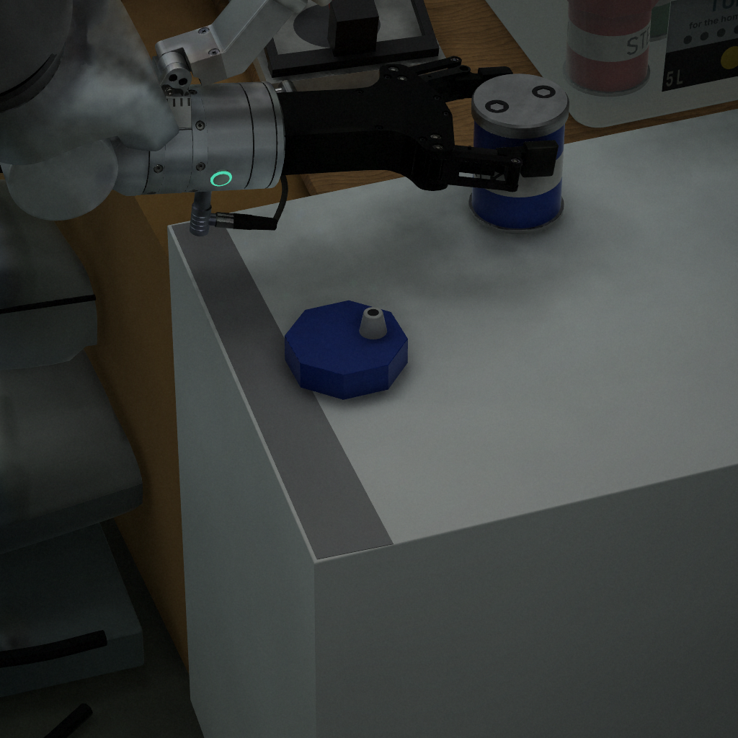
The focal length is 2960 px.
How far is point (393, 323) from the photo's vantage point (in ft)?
5.096

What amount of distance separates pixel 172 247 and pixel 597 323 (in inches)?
9.63

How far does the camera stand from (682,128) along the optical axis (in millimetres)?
1729

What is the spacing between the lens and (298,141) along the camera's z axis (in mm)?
1569

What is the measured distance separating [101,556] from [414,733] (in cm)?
45.8

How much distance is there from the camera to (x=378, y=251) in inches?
64.28

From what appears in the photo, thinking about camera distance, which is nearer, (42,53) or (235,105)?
(42,53)

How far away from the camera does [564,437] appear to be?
150.6cm

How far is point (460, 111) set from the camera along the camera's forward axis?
178.4 cm

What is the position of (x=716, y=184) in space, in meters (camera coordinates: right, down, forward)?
(0.198, -0.105, 1.684)

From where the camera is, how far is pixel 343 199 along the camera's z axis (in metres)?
1.671

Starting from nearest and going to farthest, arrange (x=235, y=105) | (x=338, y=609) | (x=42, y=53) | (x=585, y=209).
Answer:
(x=42, y=53) < (x=338, y=609) < (x=235, y=105) < (x=585, y=209)

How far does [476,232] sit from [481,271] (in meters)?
0.037

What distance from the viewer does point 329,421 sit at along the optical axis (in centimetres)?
151.6

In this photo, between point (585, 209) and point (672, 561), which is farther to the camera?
point (585, 209)

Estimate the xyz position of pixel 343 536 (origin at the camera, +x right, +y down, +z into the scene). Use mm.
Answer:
(-12, 82, 1446)

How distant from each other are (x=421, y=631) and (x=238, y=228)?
26.1 cm
